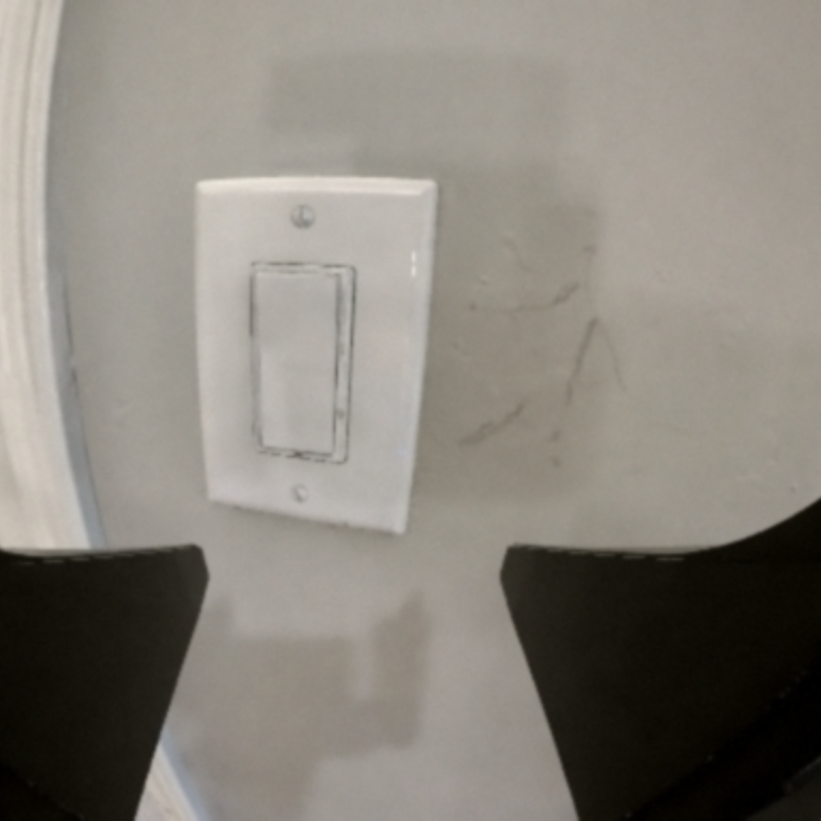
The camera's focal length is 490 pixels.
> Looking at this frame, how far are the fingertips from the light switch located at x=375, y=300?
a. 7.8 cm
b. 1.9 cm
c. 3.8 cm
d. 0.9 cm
a.
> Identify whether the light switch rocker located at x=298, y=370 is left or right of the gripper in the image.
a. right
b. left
b.
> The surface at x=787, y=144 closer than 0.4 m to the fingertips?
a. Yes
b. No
a.
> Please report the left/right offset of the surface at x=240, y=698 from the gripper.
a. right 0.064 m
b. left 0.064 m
b.
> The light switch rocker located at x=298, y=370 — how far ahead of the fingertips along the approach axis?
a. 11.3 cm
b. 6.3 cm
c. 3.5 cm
b.
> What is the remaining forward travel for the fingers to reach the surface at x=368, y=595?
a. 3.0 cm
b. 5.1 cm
b.
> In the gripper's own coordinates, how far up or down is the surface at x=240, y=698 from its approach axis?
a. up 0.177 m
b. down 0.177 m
b.
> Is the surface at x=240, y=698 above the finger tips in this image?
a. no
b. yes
a.
